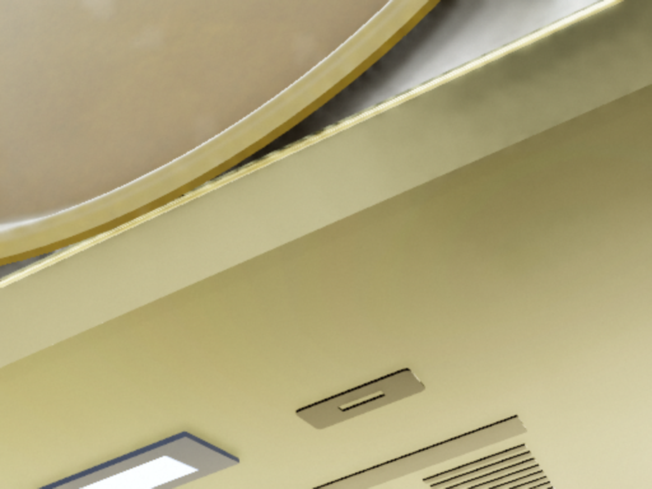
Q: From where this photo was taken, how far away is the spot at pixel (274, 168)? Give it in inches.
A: 8 in
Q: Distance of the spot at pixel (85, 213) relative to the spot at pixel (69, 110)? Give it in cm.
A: 7 cm
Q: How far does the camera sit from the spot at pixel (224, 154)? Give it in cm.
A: 17 cm
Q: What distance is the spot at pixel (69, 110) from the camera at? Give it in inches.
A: 9 in
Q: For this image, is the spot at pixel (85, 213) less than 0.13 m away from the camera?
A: no
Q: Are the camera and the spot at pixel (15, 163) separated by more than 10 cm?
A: yes
